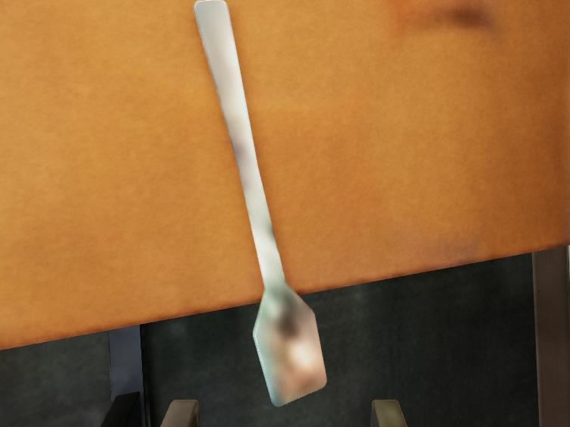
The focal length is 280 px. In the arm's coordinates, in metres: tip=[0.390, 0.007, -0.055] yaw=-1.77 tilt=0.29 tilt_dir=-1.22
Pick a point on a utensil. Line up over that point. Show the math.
Utensil: at (281, 327)
Going straight down, the gripper lands at: (276, 377)
Offset right in the picture ≈ 0.001 m
Offset up in the picture ≈ 0.019 m
Picture right, in the arm's axes = (cos(yaw), sin(yaw)) = (cos(-1.77), sin(-1.77)) = (-0.198, -0.980)
Picture up, in the arm's axes = (-sin(yaw), cos(yaw)) = (0.980, -0.198)
Move = offset right · picture right + offset up · picture up = 0.001 · (-0.198, -0.980) + 0.019 · (0.980, -0.198) = (0.018, -0.005) m
Target = tip + move = (0.390, 0.007) + (0.018, -0.005) = (0.408, 0.002) m
Distance to move = √(0.018² + (-0.005)²) = 0.019 m
Lined up before moving (within 0.02 m)? 0.019 < 0.02, so yes
